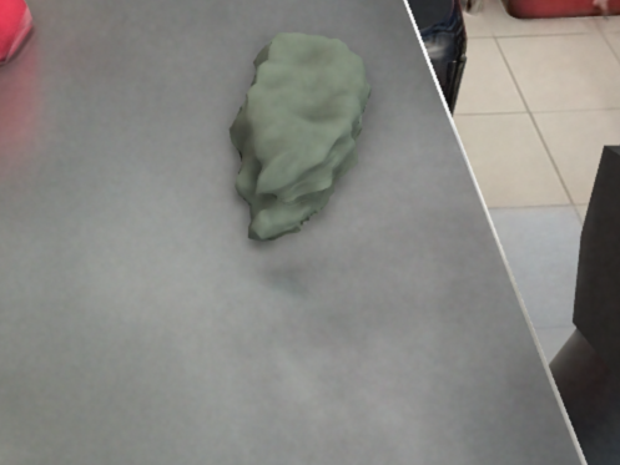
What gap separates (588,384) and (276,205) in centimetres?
41.0

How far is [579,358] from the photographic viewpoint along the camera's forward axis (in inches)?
26.20

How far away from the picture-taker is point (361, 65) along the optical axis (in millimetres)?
426

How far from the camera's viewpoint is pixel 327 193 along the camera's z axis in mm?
399

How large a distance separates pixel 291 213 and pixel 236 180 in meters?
0.037

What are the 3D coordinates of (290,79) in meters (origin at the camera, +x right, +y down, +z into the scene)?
(-0.012, -0.092, 0.419)

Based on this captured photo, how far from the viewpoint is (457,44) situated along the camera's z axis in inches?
49.31

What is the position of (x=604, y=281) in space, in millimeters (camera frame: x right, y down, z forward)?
(35, 6, 86)

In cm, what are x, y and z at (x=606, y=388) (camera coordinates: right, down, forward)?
(25.5, 13.4, 62.5)

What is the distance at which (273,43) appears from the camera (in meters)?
0.443

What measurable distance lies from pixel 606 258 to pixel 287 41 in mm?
381

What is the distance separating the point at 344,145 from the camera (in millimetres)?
402

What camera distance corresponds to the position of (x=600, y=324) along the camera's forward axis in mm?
87

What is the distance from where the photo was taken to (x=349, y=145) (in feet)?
1.329

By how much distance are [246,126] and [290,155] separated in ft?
0.145

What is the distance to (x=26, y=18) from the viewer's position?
0.460 metres
